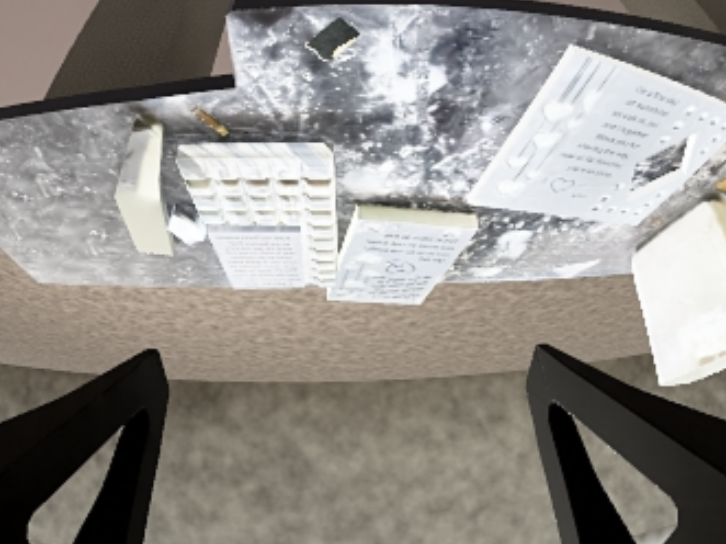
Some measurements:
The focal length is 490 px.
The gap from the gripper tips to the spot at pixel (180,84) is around 409 mm.
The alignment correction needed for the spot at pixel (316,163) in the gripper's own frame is 25 mm left and 74 mm down.
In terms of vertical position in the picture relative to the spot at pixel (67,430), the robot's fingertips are further up.
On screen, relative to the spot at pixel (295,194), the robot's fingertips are lower.
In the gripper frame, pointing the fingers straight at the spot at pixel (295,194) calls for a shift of 51 mm left and 116 mm down.
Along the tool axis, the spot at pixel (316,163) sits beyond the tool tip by 387 mm.
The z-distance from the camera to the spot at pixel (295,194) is 532 mm.
